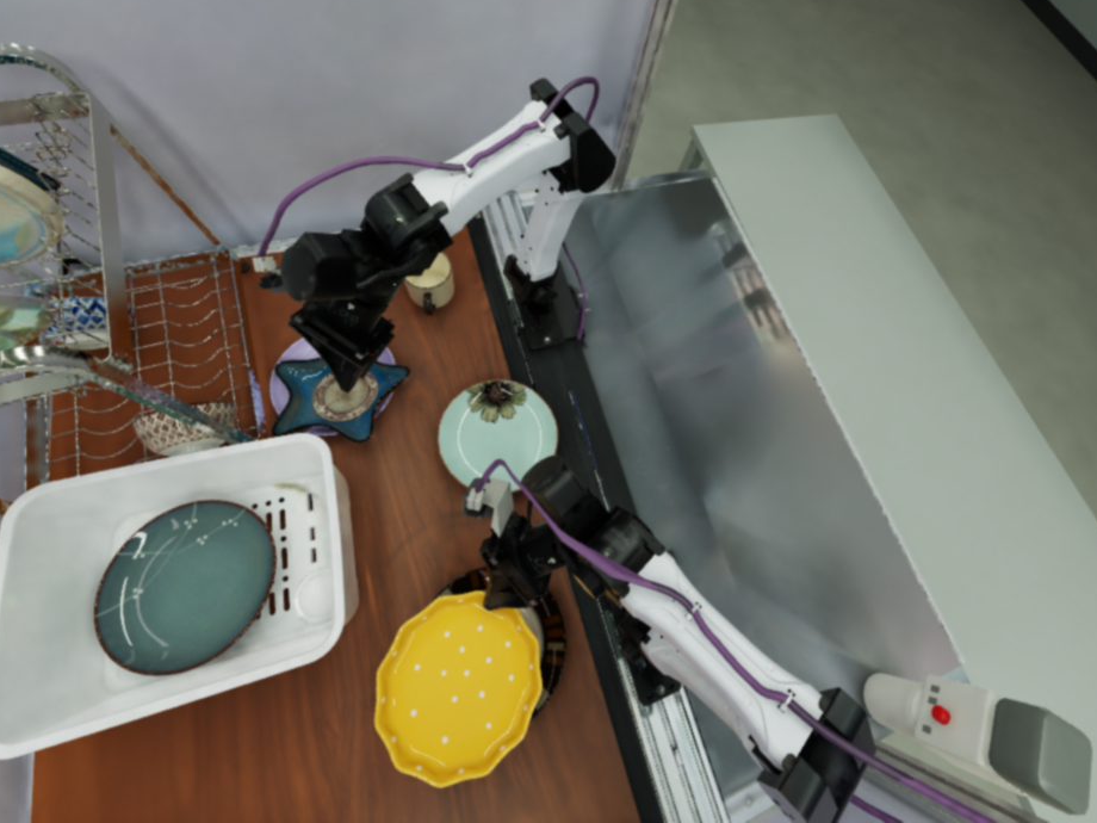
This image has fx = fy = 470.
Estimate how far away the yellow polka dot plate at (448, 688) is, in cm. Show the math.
Physical size ~ 19.2 cm
Opposite edges: (387, 653), (527, 726)
Size in the image = sqrt((527 - 387)**2 + (726 - 653)**2) = 158 px
Distance = focal length * physical size / size in the image = 470 * 19.2 / 158 = 57.1 cm
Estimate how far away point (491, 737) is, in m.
0.567
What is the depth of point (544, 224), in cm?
70.6
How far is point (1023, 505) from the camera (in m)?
1.034
